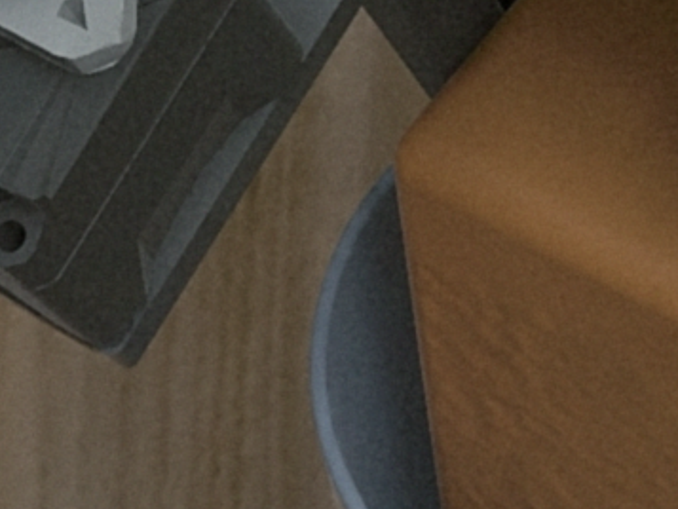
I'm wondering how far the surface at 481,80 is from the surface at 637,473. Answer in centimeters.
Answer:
A string stretched from the surface at 637,473 to the surface at 481,80 would measure 4.4 centimeters.
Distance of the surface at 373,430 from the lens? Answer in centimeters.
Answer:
The z-distance from the camera to the surface at 373,430 is 40.5 centimeters.
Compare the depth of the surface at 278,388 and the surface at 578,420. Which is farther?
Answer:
Checking the surface at 278,388 against the surface at 578,420, the farther from the camera turns out to be the surface at 278,388.
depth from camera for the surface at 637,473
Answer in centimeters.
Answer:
Judging by eye, the surface at 637,473 is 33.6 centimeters from the camera.
